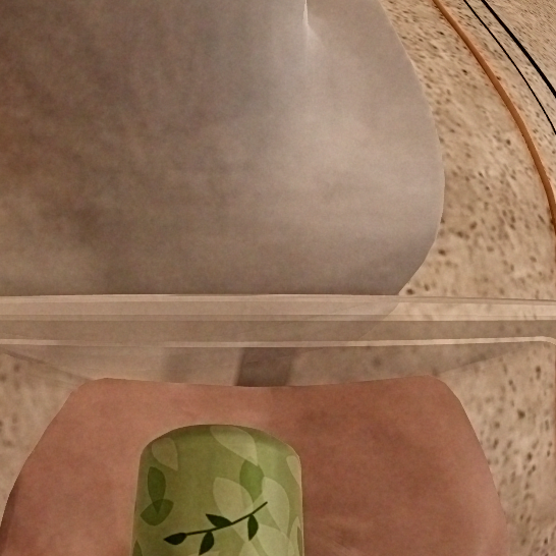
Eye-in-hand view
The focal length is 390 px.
Along the camera's viewing axis, pixel (429, 18) is 697 mm out.
Of pixel (375, 387) and pixel (125, 257), the one with the larger depth is pixel (375, 387).
Relative to the camera, pixel (0, 121) sits at a depth of 92 mm.
The z-distance from the camera to pixel (434, 440) is 267 mm.
The camera sees pixel (464, 467) at a depth of 251 mm.
The Euclidean distance from pixel (375, 387) to pixel (429, 18) measures 819 mm.
A straight line from pixel (464, 467) to pixel (0, 121) would be 340 mm long.
From where the picture was taken, pixel (275, 284) is about 207 mm away.
